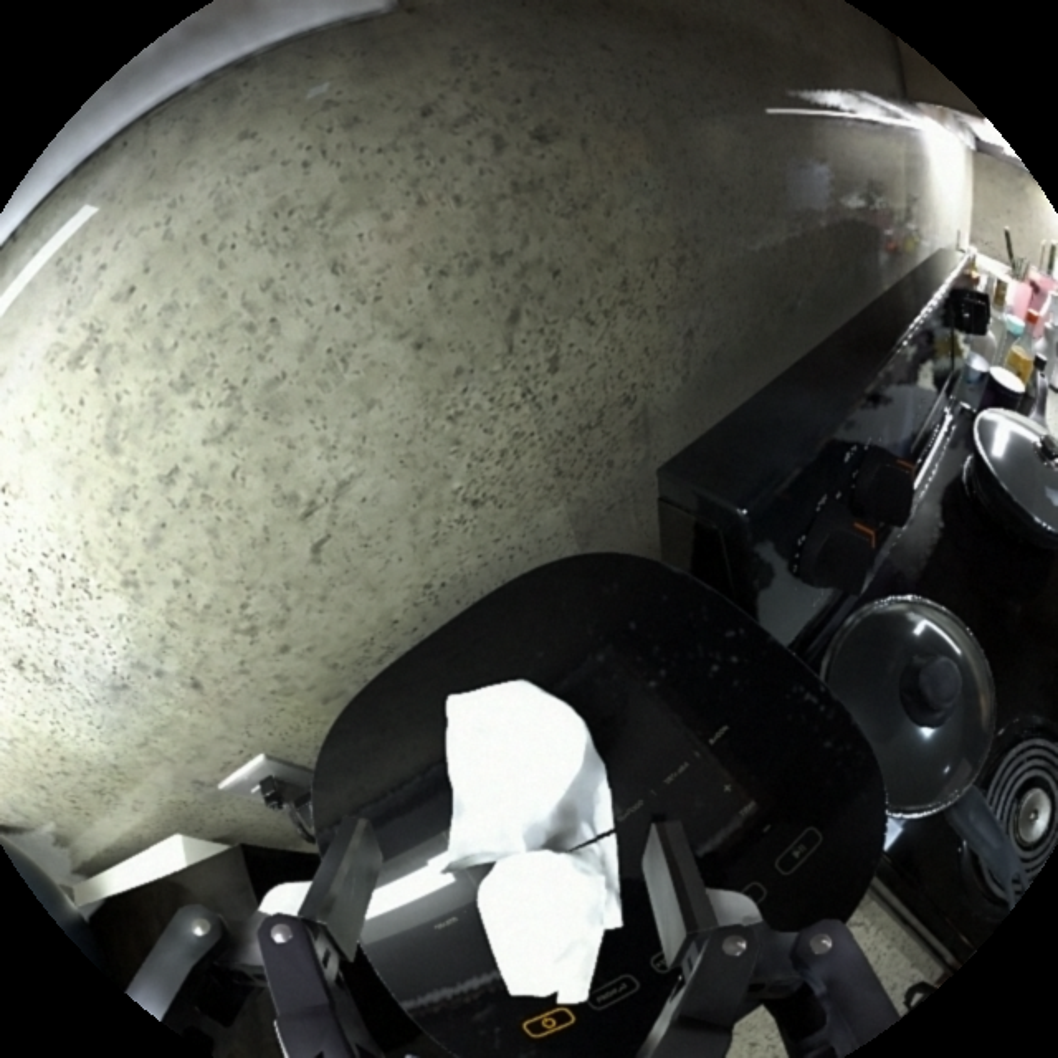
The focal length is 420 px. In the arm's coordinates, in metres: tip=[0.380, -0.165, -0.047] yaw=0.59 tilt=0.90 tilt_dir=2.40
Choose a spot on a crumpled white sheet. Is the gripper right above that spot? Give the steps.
Crumpled white sheet: at (534, 824)
Spot straight below the gripper: (541, 826)
Error right in the picture ≈ -0.002 m
Error up in the picture ≈ 0.001 m
Picture right, in the arm's axes = (cos(yaw), sin(yaw)) = (cos(0.59), sin(0.59)) = (0.831, 0.556)
Picture up, in the arm's axes = (-sin(yaw), cos(yaw)) = (-0.556, 0.831)
Move = error right × picture right + error up × picture up = -0.002 × (0.831, 0.556) + 0.001 × (-0.556, 0.831) = (-0.002, 0.000) m
Target = tip + move = (0.380, -0.165) + (-0.002, 0.000) = (0.378, -0.165) m
Length of the move = √((-0.002)² + 0.000²) = 0.002 m
Lined up (within 0.02 m)? 0.002 < 0.02, so yes
